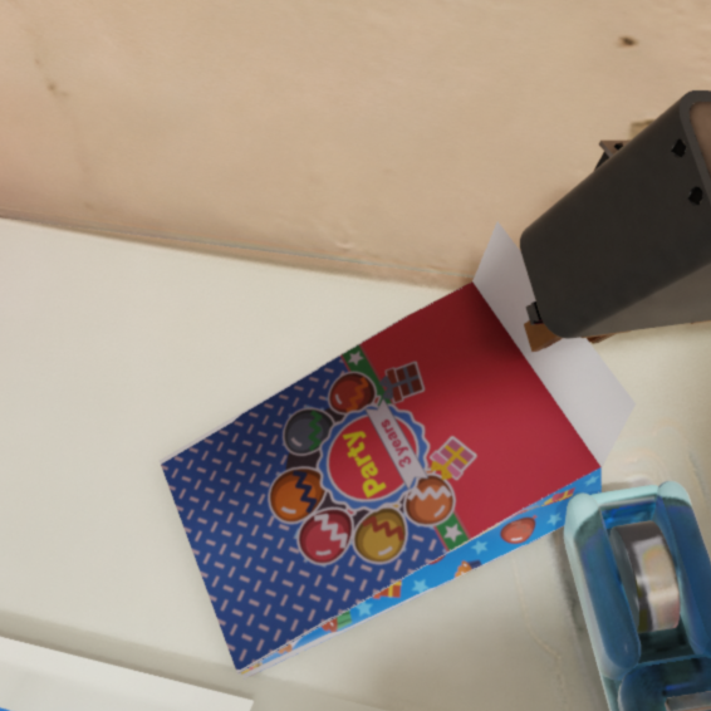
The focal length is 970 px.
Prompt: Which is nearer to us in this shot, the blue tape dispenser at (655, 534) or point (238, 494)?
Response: the blue tape dispenser at (655, 534)

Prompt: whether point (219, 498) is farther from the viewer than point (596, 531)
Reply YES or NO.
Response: YES

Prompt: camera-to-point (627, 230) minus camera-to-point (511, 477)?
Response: approx. -13.8 centimeters

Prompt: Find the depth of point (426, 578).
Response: approx. 45.4 centimeters

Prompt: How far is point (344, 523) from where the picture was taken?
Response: approx. 45.2 centimeters

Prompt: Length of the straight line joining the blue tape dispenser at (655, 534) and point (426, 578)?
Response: approx. 11.1 centimeters

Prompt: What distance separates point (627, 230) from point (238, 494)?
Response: approx. 25.4 centimeters

